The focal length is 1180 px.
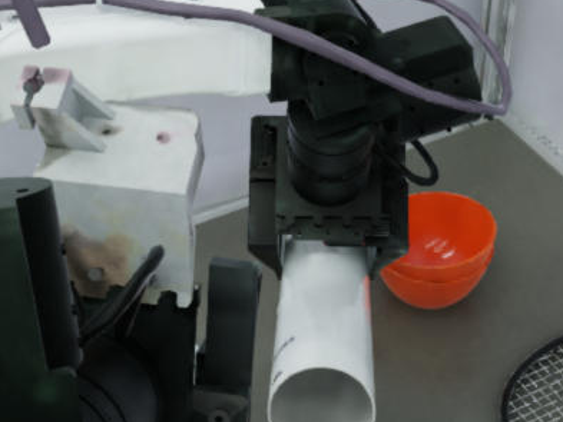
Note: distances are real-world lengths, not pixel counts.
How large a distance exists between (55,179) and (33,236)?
8.3 centimetres

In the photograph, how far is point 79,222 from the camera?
430 mm

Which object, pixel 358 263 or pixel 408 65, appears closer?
pixel 408 65

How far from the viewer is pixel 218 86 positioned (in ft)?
2.261

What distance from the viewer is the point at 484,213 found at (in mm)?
1103

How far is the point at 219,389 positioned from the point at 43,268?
0.137m

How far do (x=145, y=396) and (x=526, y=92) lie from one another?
99.2 cm

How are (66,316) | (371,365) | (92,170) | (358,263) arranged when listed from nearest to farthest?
(66,316) < (92,170) < (371,365) < (358,263)

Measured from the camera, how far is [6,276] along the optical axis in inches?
12.57

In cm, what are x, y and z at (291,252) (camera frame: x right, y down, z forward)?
(0.7, 3.0, 86.3)

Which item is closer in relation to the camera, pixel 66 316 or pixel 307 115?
pixel 66 316

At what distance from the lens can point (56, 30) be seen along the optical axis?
650 millimetres

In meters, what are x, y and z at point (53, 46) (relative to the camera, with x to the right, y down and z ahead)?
(-0.124, -0.090, 0.648)

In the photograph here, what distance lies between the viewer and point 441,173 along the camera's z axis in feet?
4.193

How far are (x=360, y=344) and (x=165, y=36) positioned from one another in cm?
22.4

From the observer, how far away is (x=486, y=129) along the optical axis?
1340 mm

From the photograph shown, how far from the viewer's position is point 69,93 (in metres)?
0.424
